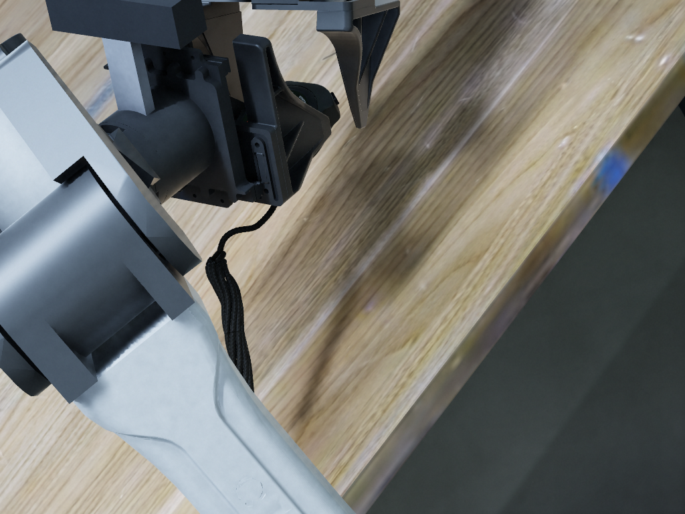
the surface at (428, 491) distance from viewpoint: 9 ft
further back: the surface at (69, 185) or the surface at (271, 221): the surface at (271, 221)
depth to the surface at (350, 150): 5 ft
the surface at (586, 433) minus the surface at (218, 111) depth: 4 ft
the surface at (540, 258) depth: 5 ft
